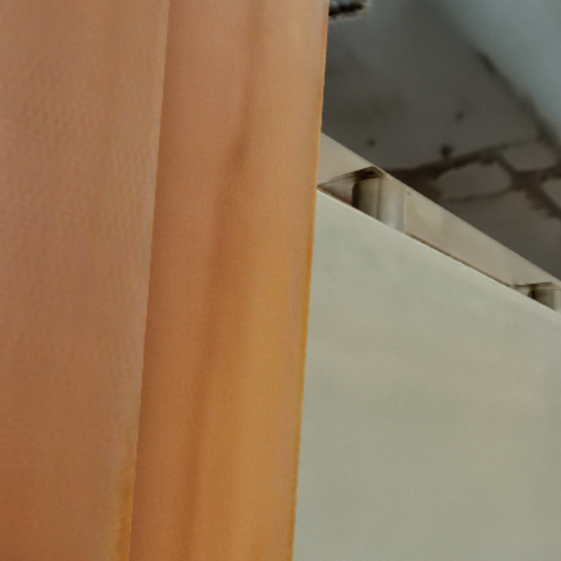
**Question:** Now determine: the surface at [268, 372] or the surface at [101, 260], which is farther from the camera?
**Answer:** the surface at [268, 372]

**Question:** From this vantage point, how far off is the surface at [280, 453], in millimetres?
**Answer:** 173 millimeters

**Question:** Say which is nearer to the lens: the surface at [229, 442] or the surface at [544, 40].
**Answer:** the surface at [229, 442]

